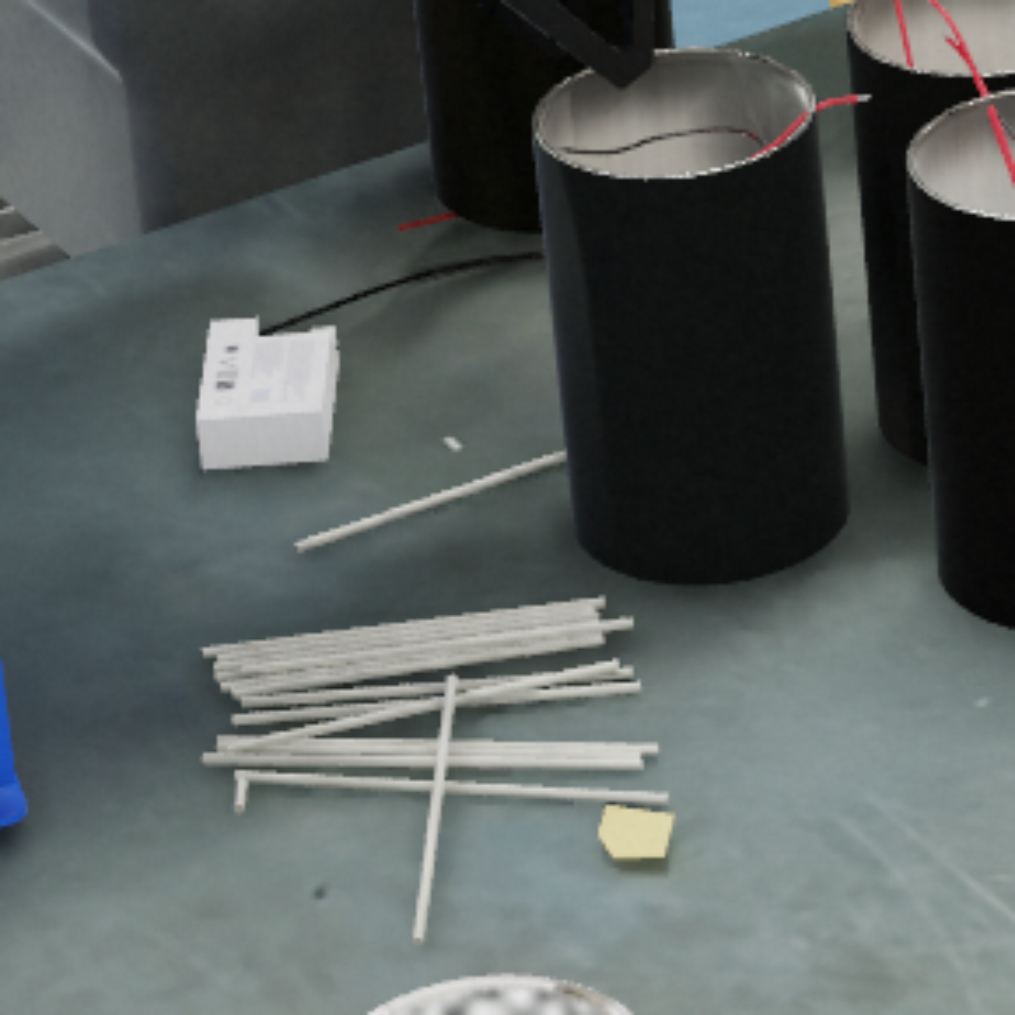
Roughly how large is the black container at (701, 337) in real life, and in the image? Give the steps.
Actual size ≈ 18.2 cm
Edge pixels: (698, 46), (698, 584)
Size in the image = 584 - 46 = 538 px
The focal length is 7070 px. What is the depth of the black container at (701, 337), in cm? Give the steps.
Depth = focal length * actual size / size in the image = 7070 * 18.2 / 538 = 239.2 cm
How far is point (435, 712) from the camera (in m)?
2.33
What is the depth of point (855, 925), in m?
2.19
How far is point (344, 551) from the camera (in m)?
2.43
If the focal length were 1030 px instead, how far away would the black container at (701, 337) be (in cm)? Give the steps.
Depth = focal length * actual size / size in the image = 1030 * 18.2 / 538 = 34.8 cm
